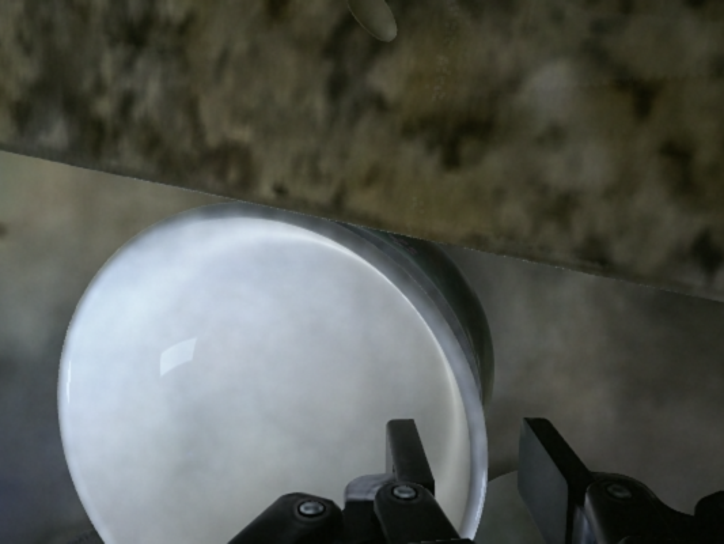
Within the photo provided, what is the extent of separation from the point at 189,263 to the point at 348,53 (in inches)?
4.47

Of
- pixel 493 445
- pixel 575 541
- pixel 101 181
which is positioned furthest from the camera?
pixel 101 181

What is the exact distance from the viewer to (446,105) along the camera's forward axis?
0.291 ft

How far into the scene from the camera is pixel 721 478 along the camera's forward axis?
0.800 ft

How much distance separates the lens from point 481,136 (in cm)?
8.8

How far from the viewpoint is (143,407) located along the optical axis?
204mm

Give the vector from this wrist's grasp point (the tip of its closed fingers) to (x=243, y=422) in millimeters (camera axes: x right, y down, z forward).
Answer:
(-71, 7, 57)

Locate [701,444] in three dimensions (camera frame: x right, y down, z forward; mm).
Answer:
(133, 67, 244)

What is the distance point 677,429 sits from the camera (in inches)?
9.69

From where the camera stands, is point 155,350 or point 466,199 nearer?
point 466,199

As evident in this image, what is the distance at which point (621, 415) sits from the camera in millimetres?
252

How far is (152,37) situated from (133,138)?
1.7 cm

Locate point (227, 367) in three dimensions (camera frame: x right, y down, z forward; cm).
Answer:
(-4.9, 3.5, 22.1)

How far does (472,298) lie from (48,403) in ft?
0.83

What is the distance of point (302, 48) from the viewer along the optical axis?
9.3 cm

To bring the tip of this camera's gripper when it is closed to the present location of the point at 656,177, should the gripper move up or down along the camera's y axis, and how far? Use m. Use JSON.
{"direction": "up", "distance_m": 0.060}

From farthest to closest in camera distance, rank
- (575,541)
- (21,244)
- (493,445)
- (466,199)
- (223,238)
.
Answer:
(21,244) → (493,445) → (223,238) → (575,541) → (466,199)

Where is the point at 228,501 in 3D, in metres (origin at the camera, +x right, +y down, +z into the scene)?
(-0.046, 0.079, 0.211)

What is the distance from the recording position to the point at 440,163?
0.09 m

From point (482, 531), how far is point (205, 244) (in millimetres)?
138

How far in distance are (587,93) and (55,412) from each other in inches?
13.29

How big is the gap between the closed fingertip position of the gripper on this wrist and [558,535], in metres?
0.04

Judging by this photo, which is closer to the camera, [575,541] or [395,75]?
[395,75]

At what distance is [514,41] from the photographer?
8.5 cm

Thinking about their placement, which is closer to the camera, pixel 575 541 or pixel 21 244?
pixel 575 541

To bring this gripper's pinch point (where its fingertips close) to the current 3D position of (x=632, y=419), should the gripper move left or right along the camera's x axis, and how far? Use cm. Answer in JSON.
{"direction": "right", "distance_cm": 8.1}
